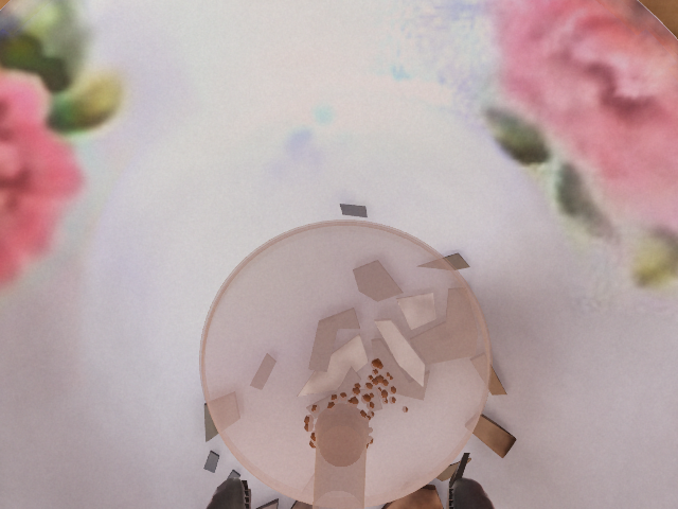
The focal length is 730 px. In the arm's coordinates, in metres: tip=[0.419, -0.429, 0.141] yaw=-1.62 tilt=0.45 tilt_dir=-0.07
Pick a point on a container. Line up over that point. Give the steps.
Container: pixel (307, 325)
Going straight down, the gripper lands at: (354, 387)
Gap right in the image ≈ -0.010 m
Gap up in the image ≈ 0.009 m
Image right, in the arm's axes = (cos(yaw), sin(yaw)) = (cos(-1.62), sin(-1.62)) = (-0.049, -0.999)
Image up, in the arm's axes = (-sin(yaw), cos(yaw)) = (0.999, -0.049)
Move = gap right · image right + gap up · image up = -0.010 · (-0.049, -0.999) + 0.009 · (0.999, -0.049) = (0.009, 0.010) m
Goal = tip + move = (0.419, -0.429) + (0.009, 0.010) = (0.428, -0.419) m
Distance to move = √(0.009² + 0.010²) = 0.013 m
Lined up already (within 0.02 m)? 0.013 < 0.02, so yes
